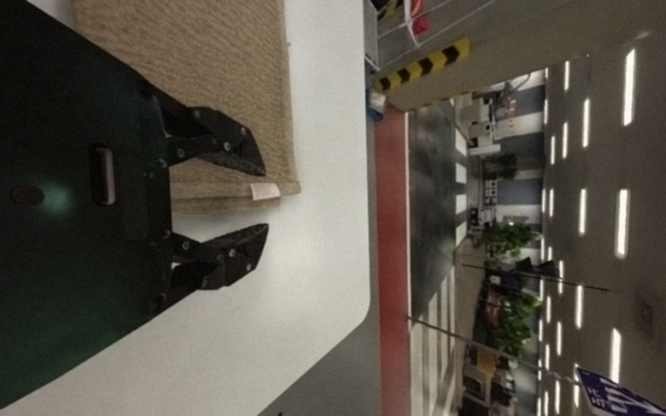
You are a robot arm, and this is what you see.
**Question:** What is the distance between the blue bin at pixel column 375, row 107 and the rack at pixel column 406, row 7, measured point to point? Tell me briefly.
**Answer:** About 673 mm.

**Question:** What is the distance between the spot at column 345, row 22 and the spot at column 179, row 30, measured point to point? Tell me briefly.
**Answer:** About 286 mm.

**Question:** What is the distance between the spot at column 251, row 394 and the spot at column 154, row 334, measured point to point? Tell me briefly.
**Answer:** About 133 mm.

